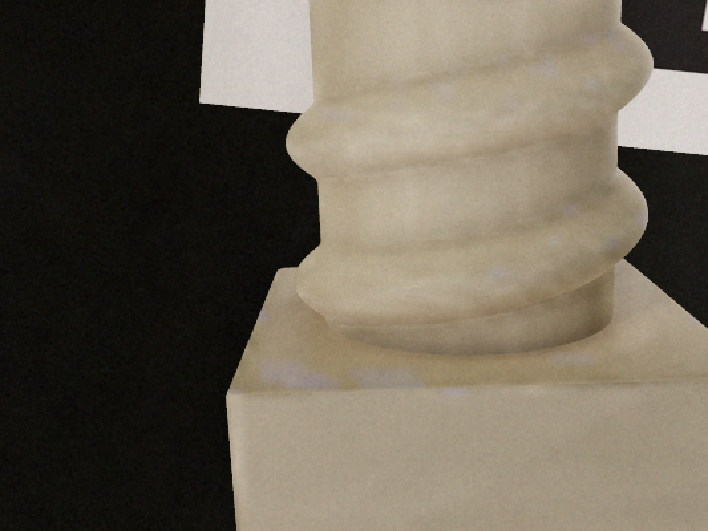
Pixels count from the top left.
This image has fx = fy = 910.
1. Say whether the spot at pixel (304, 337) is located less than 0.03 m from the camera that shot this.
no
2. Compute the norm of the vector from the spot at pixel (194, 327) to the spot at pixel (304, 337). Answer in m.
0.084 m
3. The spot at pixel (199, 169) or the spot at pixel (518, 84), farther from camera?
the spot at pixel (199, 169)
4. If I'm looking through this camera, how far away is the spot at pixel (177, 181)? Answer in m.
0.136 m
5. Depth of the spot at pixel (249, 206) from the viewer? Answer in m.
0.137 m
